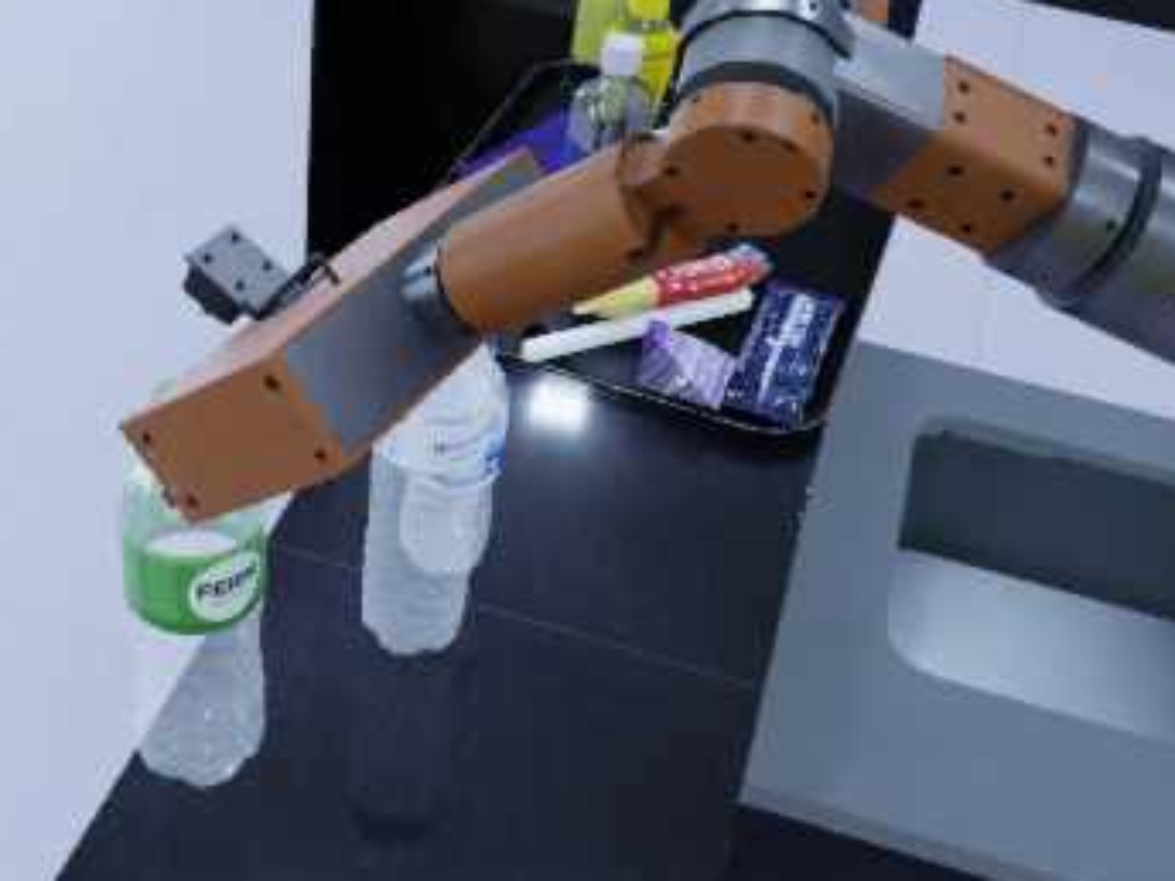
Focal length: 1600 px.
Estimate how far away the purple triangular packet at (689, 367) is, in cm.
110.8
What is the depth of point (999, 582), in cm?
168.9
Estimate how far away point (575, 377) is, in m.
1.13
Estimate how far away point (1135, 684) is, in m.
1.59
